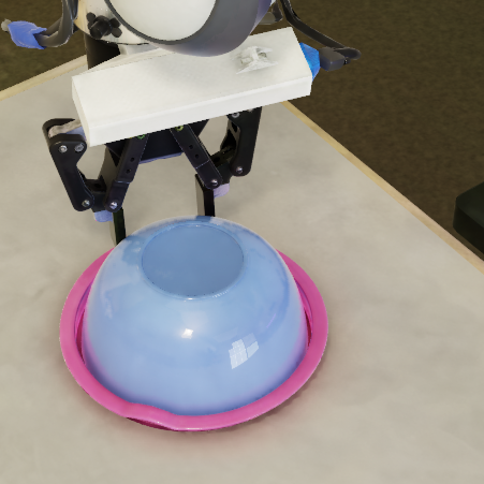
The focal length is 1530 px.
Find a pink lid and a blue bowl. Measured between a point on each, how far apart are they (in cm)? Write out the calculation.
Pink lid: at (71, 331), depth ≈ 100.1 cm
Blue bowl: at (165, 290), depth ≈ 94.2 cm
Difference across the image ≈ 6.9 cm
Depth difference = 100.1 − 94.2 = 5.9 cm
Distance = √(difference across the image² + depth difference²) = √(6.9² + 5.9²) = 9.1 cm
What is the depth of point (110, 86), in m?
0.86
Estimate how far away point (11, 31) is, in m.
0.84
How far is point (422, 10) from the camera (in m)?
2.55
